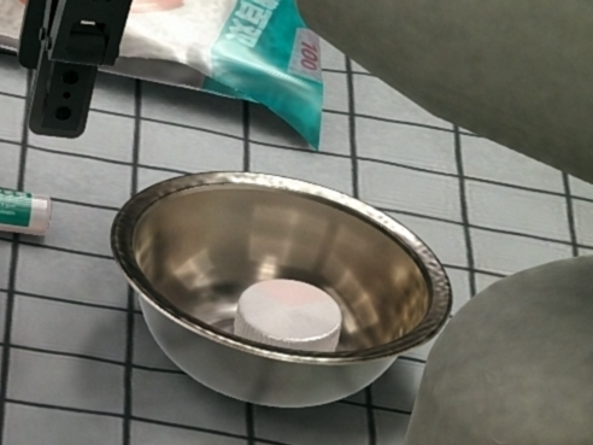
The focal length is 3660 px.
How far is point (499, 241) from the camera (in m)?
1.552
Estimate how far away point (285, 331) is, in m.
1.423
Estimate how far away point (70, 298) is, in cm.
144.8
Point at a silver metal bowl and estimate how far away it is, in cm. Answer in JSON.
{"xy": [174, 256], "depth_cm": 145.2}
